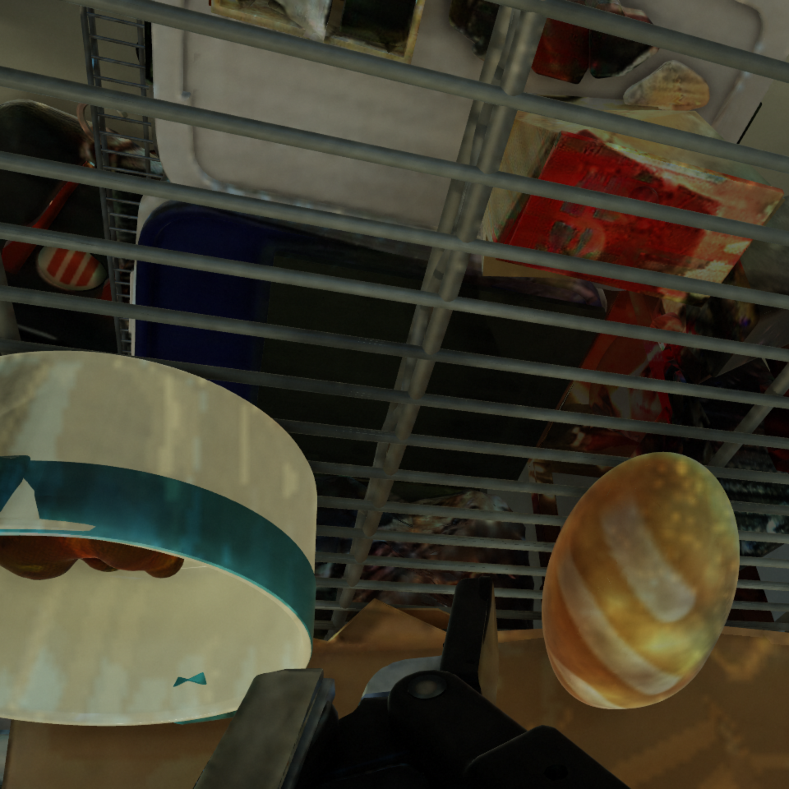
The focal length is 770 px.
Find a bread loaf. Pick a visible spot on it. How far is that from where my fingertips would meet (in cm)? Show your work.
Where the fingertips would meet: pixel (681, 590), depth ≈ 16.6 cm
Bread loaf: pixel (629, 571), depth ≈ 21.7 cm
Forward = object depth − fingertip depth = 21.7 − 16.6 = 5.1 cm
Right of the fingertips ≈ -0.3 cm
Down from the fingertips ≈ 0.8 cm
Total distance = √(forward² + right² + down²) = √(5.1² + (-0.3)² + 0.8²) = 5.2 cm
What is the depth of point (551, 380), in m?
0.79
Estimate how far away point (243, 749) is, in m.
0.09
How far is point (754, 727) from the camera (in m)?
0.36
